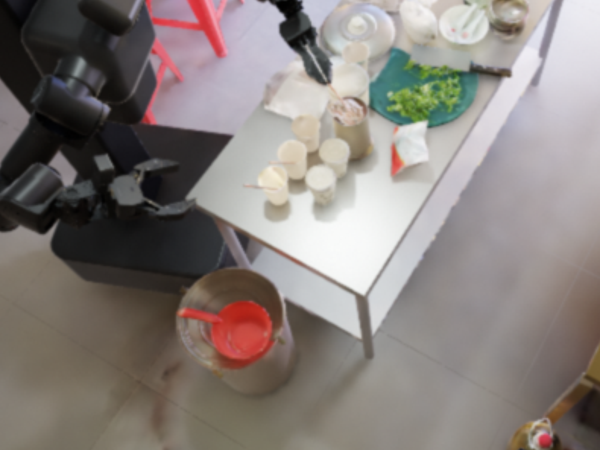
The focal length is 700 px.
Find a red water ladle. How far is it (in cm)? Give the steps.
Pixel: (245, 326)
Endpoints: (222, 308), (228, 357)
Apparent size = √((228 − 222)² + (357 − 308)²) = 49 px
Real size ≈ 14.5 cm
Distance from the camera = focal length × real size / apparent size = 700 × 14.5 / 49 = 207.1 cm
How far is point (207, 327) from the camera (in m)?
2.163
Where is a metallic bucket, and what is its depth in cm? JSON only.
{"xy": [268, 377], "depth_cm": 233.3}
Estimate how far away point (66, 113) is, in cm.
153.4
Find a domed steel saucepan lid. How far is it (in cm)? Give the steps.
Pixel: (382, 38)
Endpoints: (322, 24), (394, 37)
Apparent size = √((394 − 322)² + (37 − 24)²) = 73 px
Real size ≈ 23.1 cm
Distance from the camera = focal length × real size / apparent size = 700 × 23.1 / 73 = 221.5 cm
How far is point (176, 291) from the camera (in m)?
2.508
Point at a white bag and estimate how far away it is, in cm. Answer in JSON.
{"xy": [300, 98], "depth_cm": 206.6}
